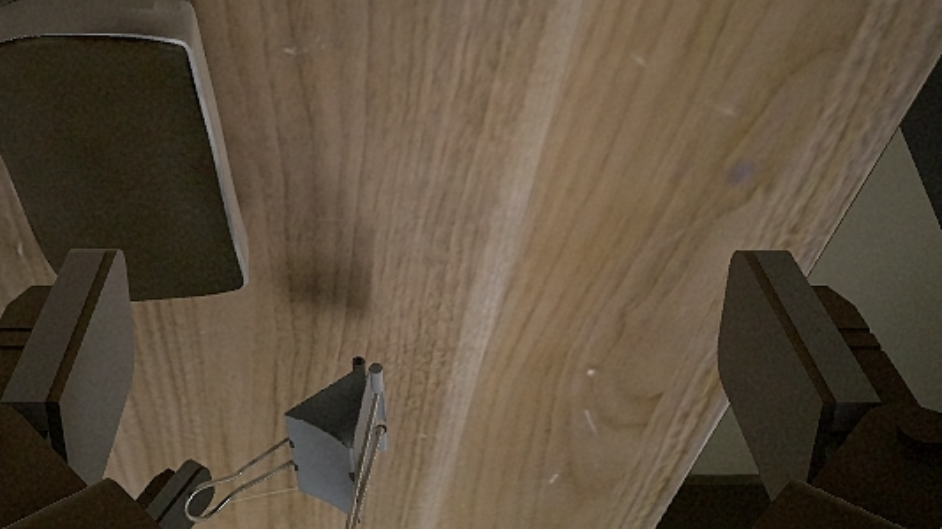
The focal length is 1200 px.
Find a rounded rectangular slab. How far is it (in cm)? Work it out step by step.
Pixel: (103, 94)
Endpoints: (5, 165), (218, 116)
Size in pixels = sqrt((218 - 5)^2 + (165 - 116)^2) = 219 px
True size ≈ 6.1 cm
Depth = focal length * true size / size in pixels = 1200 * 6.1 / 219 = 33.4 cm
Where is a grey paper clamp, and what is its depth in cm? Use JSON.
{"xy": [341, 436], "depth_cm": 41.0}
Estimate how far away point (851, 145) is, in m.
0.372
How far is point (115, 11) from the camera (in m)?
0.302
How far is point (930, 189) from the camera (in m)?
0.783
